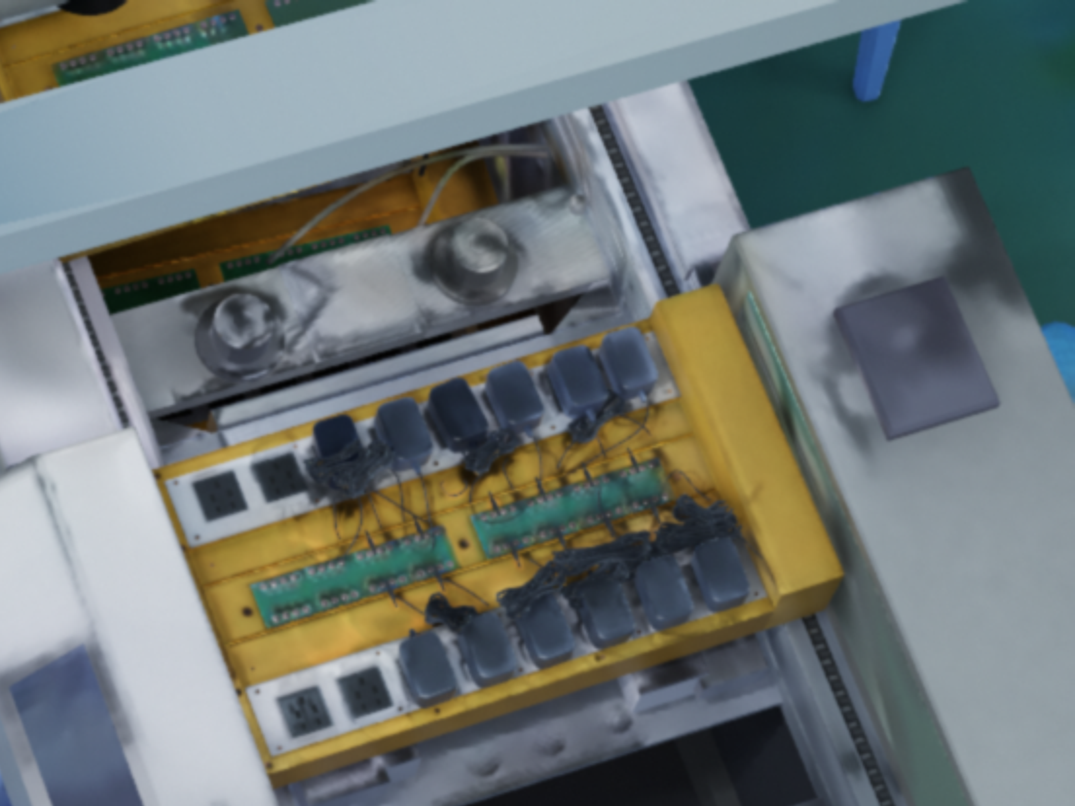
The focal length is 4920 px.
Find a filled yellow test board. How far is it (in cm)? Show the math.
Pixel: (448, 489)
Edge pixels: (450, 377), (556, 696)
Size in pixels = sqrt((556 - 450)^2 + (696 - 377)^2) = 336 px
Real size ≈ 30.4 cm
Depth = focal length * real size / size in pixels = 4920 * 30.4 / 336 = 445.1 cm
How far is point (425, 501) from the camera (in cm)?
443.7
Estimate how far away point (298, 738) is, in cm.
432.8
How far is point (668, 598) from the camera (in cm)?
438.9
